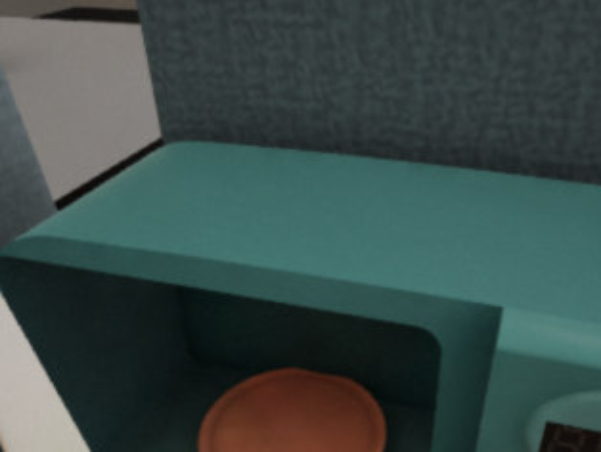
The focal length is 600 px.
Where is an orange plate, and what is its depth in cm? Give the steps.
Position in the image: (322, 441)
Endpoints: (199, 439), (386, 439)
Span in pixels = 386 - 199 = 187 px
Real span ≈ 8.0 cm
Depth = focal length × real span / span in pixels = 600 × 8.0 / 187 = 25.7 cm
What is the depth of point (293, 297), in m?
0.157
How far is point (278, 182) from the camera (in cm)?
19.8
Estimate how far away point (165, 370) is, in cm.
29.3
